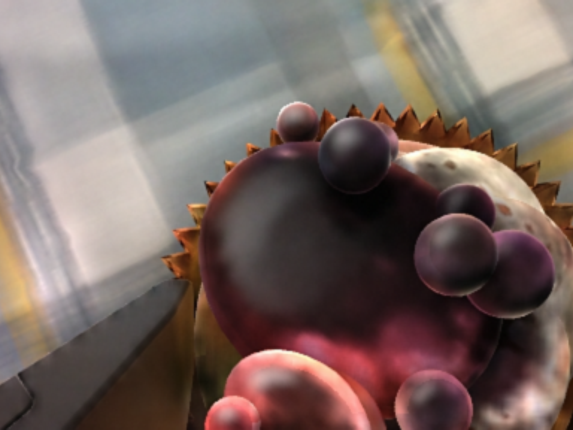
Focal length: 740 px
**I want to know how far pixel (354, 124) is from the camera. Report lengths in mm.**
79 millimeters.

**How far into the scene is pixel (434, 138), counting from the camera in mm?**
112 millimeters.

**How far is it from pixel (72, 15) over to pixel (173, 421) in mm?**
97 millimeters.

